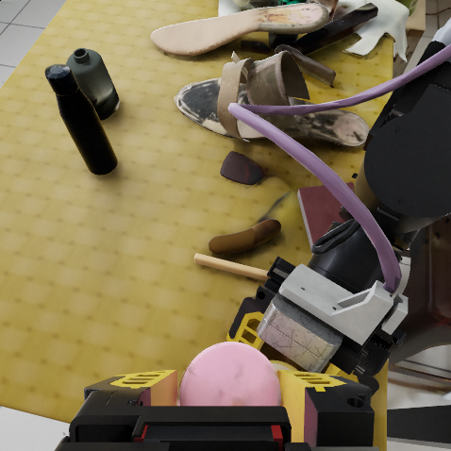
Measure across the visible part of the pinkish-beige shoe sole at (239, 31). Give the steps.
True size: about 23.4 cm
Edges: (152, 41), (327, 21)
Apparent size = sqrt((327 - 152)^2 + (41 - 21)^2) = 176 px
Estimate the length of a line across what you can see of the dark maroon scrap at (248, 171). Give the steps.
True size: about 4.9 cm
Edges: (223, 161), (263, 178)
Apparent size = sqrt((263 - 223)^2 + (178 - 161)^2) = 43 px
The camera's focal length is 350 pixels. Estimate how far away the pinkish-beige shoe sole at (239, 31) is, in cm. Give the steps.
Depth = focal length * true size / apparent size = 350 * 23.4 / 176 = 46.5 cm
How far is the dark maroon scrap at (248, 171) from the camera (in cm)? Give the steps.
Depth = focal length * true size / apparent size = 350 * 4.9 / 43 = 39.9 cm
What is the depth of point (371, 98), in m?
0.262
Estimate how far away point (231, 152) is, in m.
0.403
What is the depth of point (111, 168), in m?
0.391
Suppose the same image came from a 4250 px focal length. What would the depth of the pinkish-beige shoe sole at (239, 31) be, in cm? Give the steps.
Depth = focal length * true size / apparent size = 4250 * 23.4 / 176 = 565.1 cm
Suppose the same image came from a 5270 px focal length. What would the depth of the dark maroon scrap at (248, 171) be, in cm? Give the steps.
Depth = focal length * true size / apparent size = 5270 * 4.9 / 43 = 600.5 cm
